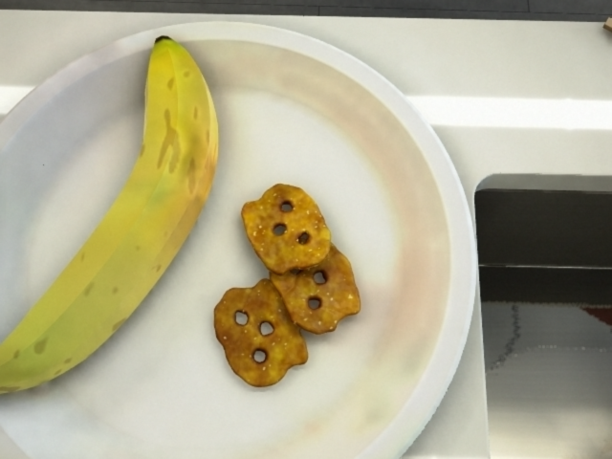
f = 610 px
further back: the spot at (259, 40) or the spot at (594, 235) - the spot at (594, 235)
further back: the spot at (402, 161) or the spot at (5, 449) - the spot at (402, 161)
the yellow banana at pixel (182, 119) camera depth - 261 mm
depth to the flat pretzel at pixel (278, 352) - 256 mm
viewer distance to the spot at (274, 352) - 256 mm
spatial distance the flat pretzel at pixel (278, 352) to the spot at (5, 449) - 111 mm
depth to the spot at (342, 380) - 256 mm
